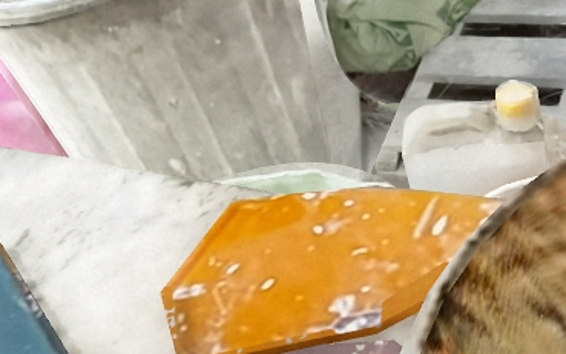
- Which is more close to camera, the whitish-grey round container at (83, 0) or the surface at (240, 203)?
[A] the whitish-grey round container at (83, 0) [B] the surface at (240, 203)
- B
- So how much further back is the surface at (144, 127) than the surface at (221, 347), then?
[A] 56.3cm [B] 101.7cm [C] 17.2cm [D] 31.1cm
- B
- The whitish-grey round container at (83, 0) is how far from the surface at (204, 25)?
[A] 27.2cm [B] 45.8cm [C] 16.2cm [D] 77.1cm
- C
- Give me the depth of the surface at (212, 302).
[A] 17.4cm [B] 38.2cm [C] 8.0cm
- B
